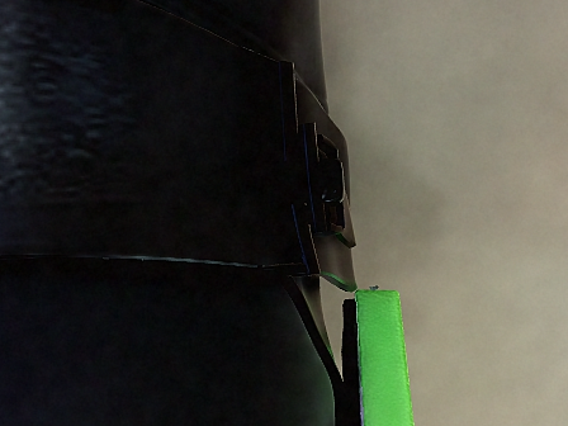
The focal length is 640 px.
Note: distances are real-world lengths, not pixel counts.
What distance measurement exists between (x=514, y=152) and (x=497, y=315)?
6.5cm

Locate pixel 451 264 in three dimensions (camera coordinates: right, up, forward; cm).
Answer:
(5.5, -1.7, 20.6)

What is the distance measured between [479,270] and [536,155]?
0.142 feet

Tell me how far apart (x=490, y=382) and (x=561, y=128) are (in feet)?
0.346

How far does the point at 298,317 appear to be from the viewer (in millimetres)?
78

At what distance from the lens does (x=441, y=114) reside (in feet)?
0.576

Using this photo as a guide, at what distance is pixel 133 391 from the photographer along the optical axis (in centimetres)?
4.7

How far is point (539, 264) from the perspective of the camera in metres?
0.218

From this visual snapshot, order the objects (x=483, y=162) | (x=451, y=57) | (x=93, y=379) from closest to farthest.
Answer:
(x=93, y=379) → (x=451, y=57) → (x=483, y=162)

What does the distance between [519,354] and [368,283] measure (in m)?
0.080

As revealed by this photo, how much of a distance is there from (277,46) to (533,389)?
0.221 m

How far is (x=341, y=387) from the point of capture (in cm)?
9.0

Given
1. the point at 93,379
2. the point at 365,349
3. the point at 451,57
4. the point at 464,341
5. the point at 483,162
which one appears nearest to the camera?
the point at 93,379

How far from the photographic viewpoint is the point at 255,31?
0.248 ft

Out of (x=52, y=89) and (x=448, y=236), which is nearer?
(x=52, y=89)

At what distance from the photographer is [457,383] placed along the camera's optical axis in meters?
0.239

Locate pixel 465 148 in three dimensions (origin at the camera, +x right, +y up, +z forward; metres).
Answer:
(0.053, 0.019, 0.184)

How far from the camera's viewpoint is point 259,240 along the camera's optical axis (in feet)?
0.216

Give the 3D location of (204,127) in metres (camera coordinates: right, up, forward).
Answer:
(-0.008, 0.009, 0.064)

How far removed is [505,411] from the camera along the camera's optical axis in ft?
0.841

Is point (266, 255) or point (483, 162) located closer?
point (266, 255)

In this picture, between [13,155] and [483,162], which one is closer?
[13,155]
